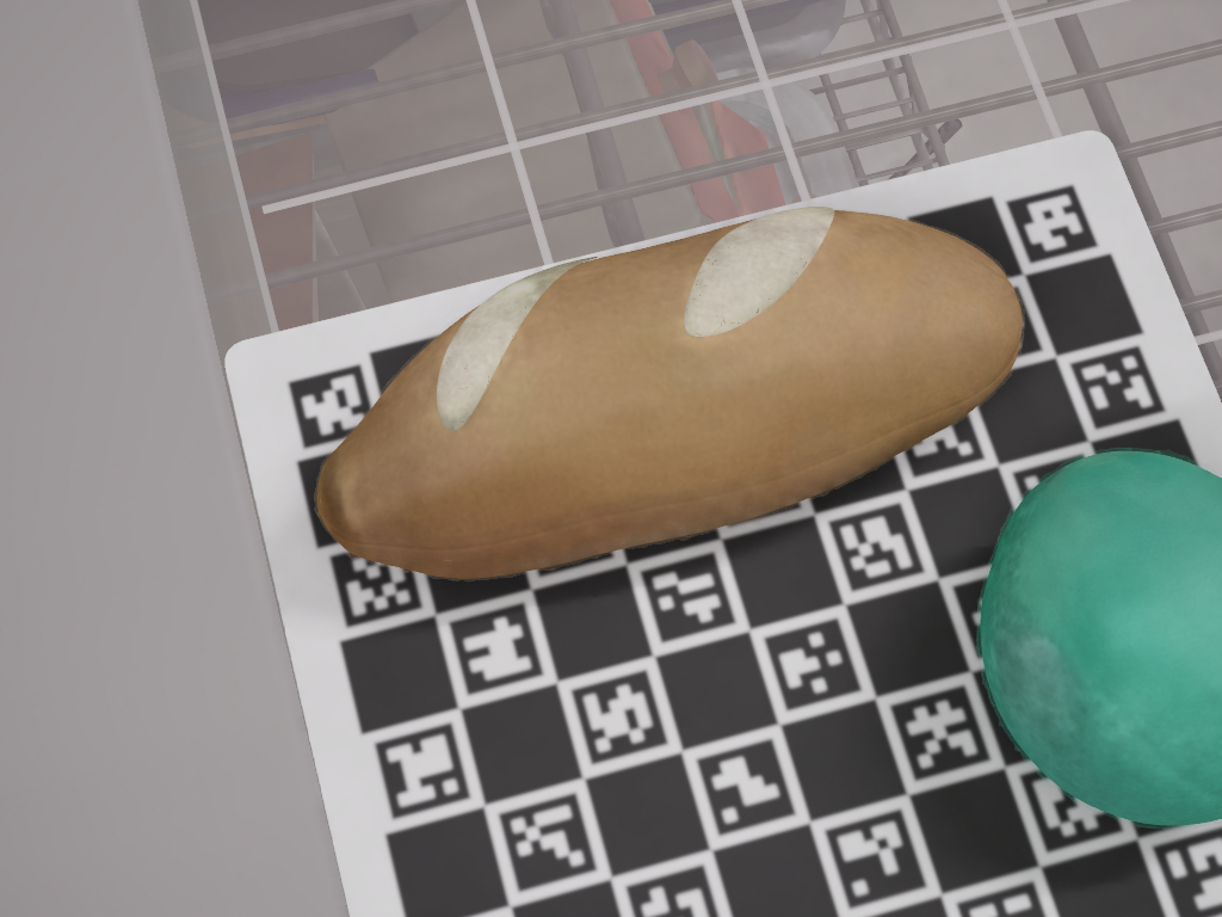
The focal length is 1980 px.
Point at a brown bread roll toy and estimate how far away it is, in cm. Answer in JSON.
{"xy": [489, 457], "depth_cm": 35.8}
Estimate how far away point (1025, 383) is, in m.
0.417
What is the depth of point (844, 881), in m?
0.380
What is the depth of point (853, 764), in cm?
38.8
